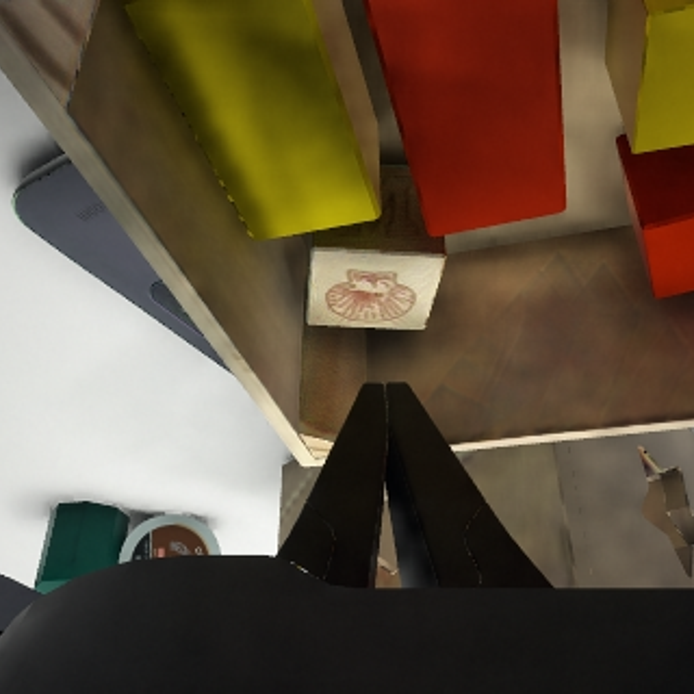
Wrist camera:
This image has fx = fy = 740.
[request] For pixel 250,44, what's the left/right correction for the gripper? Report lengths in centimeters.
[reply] left: 2.2
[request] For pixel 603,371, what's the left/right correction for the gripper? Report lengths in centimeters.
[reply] right: 5.3
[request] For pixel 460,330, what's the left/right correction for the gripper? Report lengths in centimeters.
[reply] right: 2.2
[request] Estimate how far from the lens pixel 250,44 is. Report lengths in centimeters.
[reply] 11.5
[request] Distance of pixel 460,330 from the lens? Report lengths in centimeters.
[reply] 18.8
